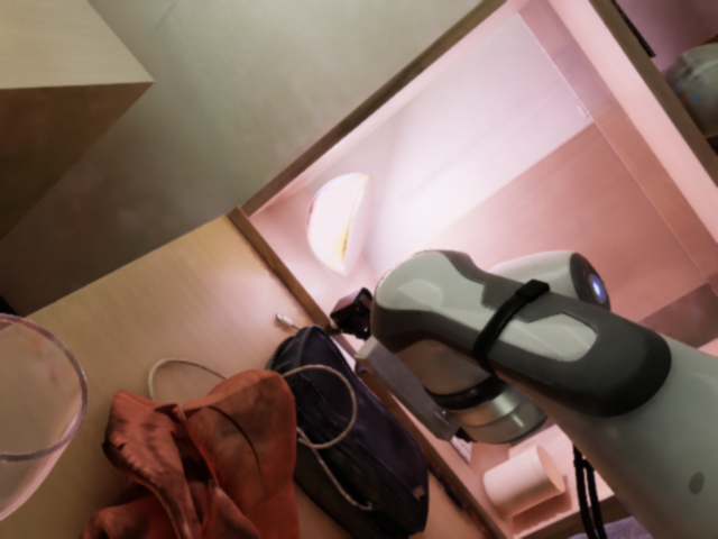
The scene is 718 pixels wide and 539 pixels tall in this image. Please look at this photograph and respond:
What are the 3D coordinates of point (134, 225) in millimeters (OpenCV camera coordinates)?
(-427, -84, 1128)

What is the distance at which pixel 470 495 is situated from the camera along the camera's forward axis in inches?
32.07

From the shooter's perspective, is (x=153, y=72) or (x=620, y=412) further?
(x=153, y=72)

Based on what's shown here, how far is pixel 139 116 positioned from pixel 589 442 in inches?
38.53

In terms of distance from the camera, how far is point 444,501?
0.782m

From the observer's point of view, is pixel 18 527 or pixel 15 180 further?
pixel 15 180

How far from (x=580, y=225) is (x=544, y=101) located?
0.650 feet

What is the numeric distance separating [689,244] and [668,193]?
8.4 cm

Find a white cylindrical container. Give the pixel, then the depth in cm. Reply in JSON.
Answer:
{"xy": [526, 480], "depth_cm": 82.6}

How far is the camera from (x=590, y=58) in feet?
2.682

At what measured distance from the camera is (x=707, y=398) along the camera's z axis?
283 millimetres

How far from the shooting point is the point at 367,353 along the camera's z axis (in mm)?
567

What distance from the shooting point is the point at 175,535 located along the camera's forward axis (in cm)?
36.2

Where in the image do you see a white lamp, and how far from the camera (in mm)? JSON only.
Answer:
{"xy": [331, 241], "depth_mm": 792}

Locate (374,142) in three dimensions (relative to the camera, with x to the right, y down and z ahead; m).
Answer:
(0.025, -0.212, 0.987)

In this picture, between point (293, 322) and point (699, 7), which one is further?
point (699, 7)

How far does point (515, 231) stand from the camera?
3.030 ft

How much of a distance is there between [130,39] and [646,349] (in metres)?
1.001

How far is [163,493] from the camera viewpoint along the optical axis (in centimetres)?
33.4
